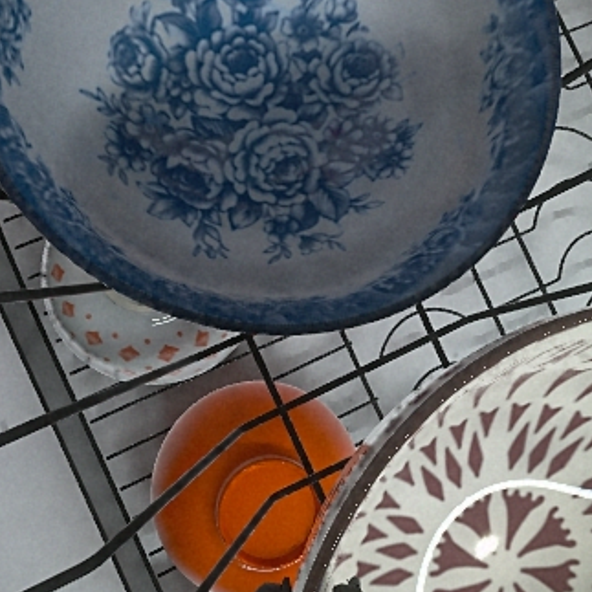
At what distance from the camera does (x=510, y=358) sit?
3.29 inches

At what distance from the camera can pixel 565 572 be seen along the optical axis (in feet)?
0.433

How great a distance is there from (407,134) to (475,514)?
3.68 inches

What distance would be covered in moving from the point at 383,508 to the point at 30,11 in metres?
0.123

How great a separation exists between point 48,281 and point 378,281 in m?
0.216

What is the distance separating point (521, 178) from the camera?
0.404ft

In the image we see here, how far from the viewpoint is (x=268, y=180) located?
0.526 feet

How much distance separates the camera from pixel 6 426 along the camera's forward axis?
33.6cm

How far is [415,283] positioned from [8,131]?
0.269 feet

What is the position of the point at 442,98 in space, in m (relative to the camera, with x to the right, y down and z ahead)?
(0.037, -0.050, 0.152)

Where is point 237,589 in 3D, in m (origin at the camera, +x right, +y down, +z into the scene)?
(-0.028, 0.138, 0.285)

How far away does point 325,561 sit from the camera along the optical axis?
0.075 meters

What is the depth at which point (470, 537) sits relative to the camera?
5.05 inches

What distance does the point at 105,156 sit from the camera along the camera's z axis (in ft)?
0.469

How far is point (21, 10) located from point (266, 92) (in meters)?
0.064

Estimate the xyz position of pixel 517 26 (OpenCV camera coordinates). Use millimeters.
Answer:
(48, -59, 132)

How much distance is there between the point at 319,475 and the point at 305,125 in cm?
9.5

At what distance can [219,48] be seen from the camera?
0.160m
